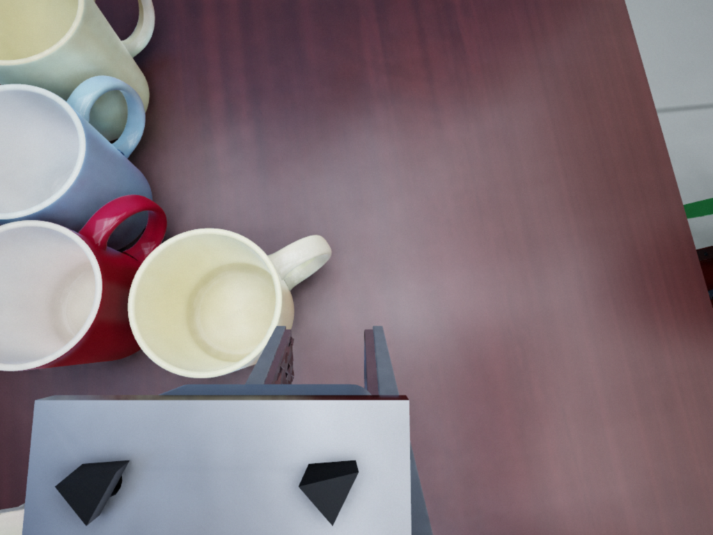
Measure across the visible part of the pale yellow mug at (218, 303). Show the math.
Actual size ≈ 9.5 cm
Edge pixels: (128, 298), (293, 308)
Size in pixels = sqrt((293 - 128)^2 + (308 - 298)^2) = 165 px
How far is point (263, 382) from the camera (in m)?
0.111
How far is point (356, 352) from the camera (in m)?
0.317
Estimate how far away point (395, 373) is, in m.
0.317
